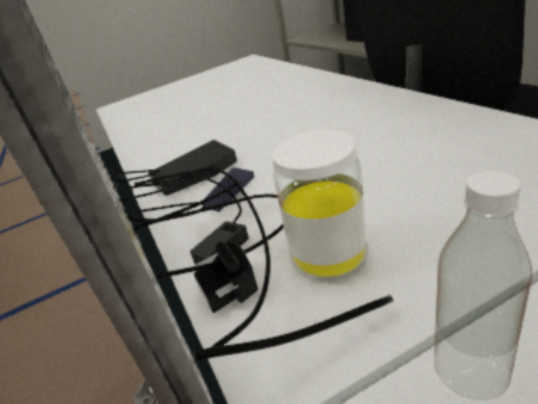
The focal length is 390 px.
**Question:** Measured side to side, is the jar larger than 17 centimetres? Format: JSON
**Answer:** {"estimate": false}

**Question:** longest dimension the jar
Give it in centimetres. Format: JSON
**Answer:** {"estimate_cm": 19.0}

